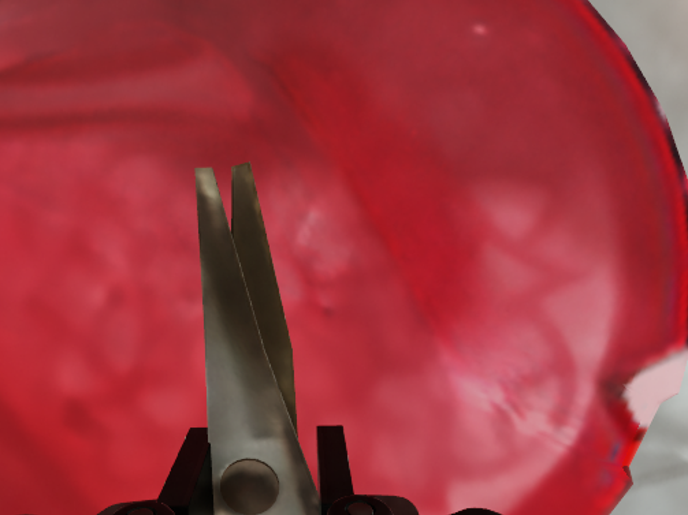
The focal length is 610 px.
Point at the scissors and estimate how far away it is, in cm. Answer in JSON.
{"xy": [260, 391], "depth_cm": 14.1}
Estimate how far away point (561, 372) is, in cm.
24.8
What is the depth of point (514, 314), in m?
0.247
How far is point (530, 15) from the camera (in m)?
0.230
